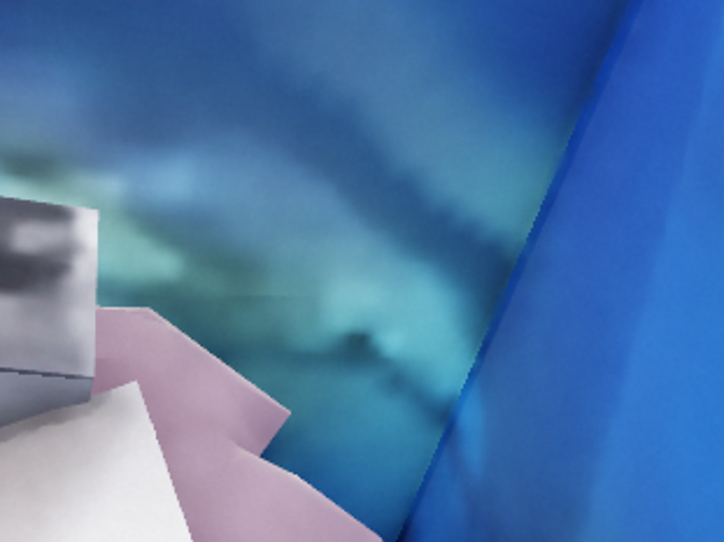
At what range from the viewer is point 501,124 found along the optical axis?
0.262 meters

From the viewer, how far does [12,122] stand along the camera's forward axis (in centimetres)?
24.9

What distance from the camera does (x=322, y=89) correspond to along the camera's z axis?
0.251 m

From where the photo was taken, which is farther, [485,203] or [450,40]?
[485,203]

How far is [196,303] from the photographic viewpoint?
0.942 feet

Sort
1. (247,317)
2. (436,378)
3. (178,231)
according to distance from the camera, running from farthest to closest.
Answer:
(436,378)
(247,317)
(178,231)

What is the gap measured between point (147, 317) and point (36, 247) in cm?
3.8

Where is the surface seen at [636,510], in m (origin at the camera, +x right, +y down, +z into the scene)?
(0.053, 0.046, 0.217)

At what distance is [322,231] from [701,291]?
0.102 meters

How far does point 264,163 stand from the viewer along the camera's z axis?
0.861ft

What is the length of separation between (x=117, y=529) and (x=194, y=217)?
13.9 centimetres

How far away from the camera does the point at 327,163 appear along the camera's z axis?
26.4 cm

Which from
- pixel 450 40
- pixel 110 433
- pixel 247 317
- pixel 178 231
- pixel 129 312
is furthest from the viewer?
pixel 247 317

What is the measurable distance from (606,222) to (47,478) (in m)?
0.142

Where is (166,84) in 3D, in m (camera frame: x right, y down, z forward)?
(-0.042, -0.040, 0.247)

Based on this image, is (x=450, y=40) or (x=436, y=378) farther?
(x=436, y=378)

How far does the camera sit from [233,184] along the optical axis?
265 millimetres

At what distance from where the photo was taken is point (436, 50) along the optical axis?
0.248 m

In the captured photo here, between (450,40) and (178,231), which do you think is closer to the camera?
(450,40)

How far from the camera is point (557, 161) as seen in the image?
0.270 meters

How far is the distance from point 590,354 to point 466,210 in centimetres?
5.2

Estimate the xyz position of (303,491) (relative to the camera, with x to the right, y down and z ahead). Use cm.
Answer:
(-1.0, 3.8, 19.2)

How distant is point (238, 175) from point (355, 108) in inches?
1.24
